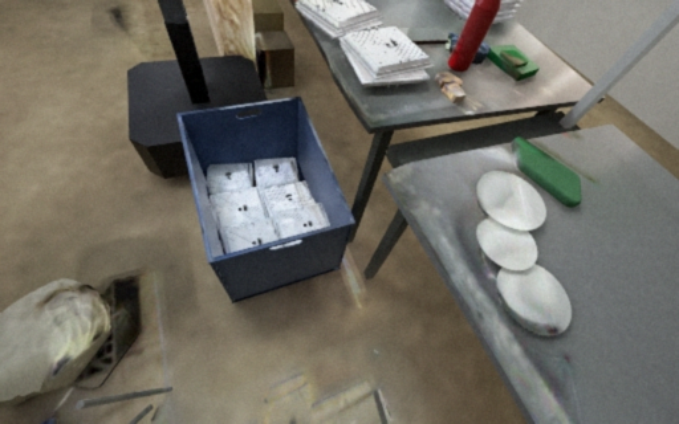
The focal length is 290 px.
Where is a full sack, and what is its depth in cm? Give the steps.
Pixel: (56, 347)
Endpoints: (32, 291), (64, 386)
Size in pixels = √((64 - 32)² + (386 - 291)²) = 100 px
Real size ≈ 31.2 cm
Depth = focal length × real size / size in pixels = 290 × 31.2 / 100 = 90.5 cm
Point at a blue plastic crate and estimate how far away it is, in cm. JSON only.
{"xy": [260, 135], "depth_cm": 133.8}
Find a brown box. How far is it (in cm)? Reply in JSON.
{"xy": [280, 57], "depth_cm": 172.6}
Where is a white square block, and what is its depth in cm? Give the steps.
Pixel: (249, 203)
Endpoints: (215, 218), (265, 206)
Size in pixels = √((265 - 215)² + (218 - 206)²) = 51 px
Real size ≈ 19.6 cm
Depth = focal length × real size / size in pixels = 290 × 19.6 / 51 = 111.5 cm
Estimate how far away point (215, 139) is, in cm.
126.1
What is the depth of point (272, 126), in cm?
132.0
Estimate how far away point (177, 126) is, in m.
1.28
